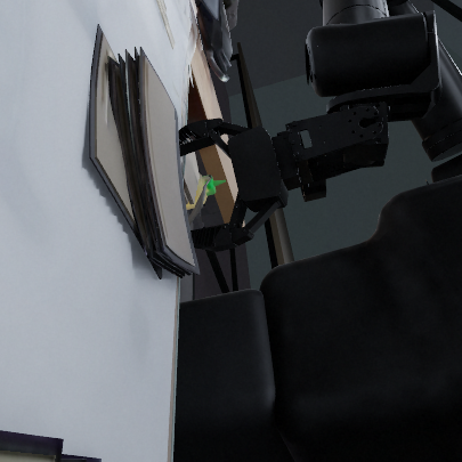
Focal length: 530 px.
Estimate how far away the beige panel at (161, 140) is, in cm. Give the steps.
Physical span ≈ 18.7 cm
Edge pixels: (150, 61), (179, 265)
Span in pixels = √((179 - 150)² + (265 - 61)²) = 206 px
Depth = focal length × physical span / span in pixels = 530 × 18.7 / 206 = 48.1 cm
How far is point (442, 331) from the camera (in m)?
0.47
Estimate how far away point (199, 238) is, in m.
0.57
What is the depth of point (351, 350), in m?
0.51
